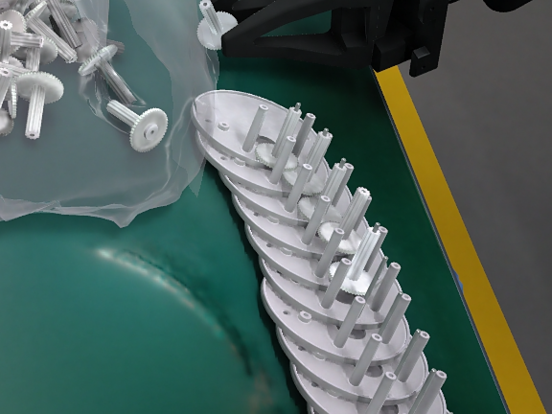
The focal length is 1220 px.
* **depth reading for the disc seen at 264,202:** 53.7cm.
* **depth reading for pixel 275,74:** 63.7cm.
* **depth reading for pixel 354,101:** 65.1cm.
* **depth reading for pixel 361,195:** 51.4cm.
